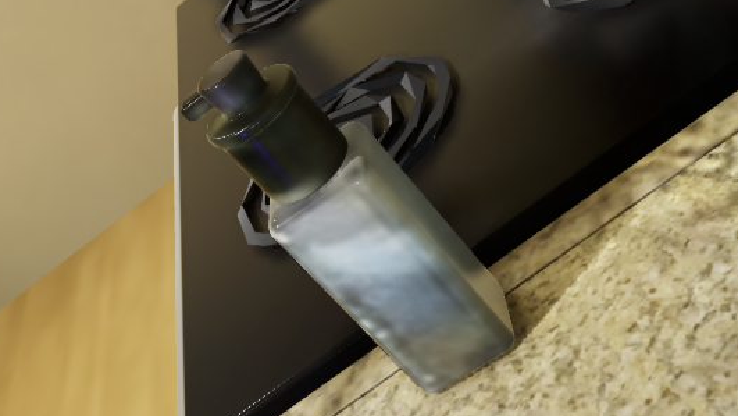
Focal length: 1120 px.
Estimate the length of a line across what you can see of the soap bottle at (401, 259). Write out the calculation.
Actual size ≈ 6.5 cm
Edges: (347, 314), (443, 219)
Size in the image = √((443 - 347)² + (314 - 219)²) = 135 px
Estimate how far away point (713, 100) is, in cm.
56.9
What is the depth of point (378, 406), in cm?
56.1
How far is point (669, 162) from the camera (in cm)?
55.9
